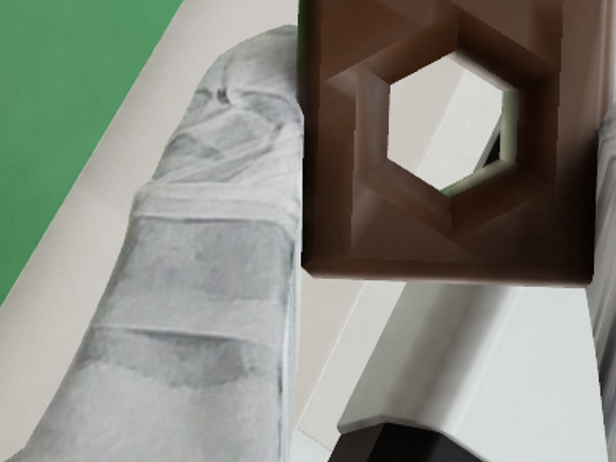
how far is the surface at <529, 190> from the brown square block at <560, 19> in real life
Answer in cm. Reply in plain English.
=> Looks like 1.4cm.
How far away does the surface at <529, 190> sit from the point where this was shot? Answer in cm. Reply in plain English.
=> It's about 11.0cm away.
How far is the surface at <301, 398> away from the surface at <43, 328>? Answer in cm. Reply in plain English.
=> approx 6.1cm
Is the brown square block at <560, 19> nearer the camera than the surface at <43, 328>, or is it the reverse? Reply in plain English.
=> The nearer one is the brown square block at <560, 19>.
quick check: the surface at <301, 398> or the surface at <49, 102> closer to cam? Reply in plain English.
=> The surface at <49, 102>, it seems.
